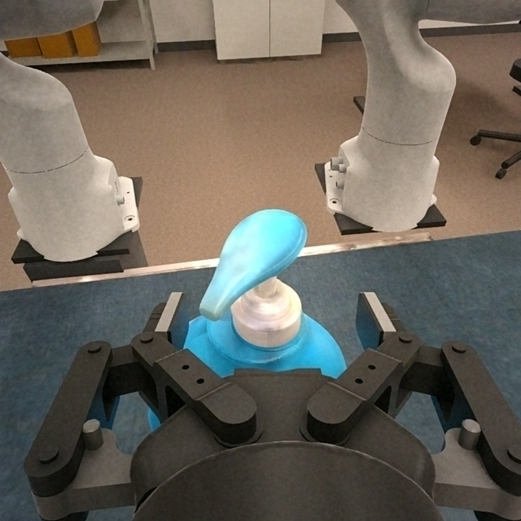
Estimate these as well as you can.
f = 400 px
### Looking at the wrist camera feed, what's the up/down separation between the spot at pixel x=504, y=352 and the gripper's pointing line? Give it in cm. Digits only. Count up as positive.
-18.3

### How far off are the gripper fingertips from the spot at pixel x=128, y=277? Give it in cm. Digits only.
41.0

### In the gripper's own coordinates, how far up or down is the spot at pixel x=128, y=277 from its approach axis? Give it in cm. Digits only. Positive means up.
-14.4

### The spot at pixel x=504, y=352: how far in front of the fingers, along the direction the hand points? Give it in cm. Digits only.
20.7

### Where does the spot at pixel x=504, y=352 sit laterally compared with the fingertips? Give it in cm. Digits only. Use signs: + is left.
-28.1

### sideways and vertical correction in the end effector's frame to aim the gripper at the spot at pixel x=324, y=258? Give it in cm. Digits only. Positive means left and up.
-8.9, -12.8

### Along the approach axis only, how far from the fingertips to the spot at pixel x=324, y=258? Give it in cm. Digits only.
36.1

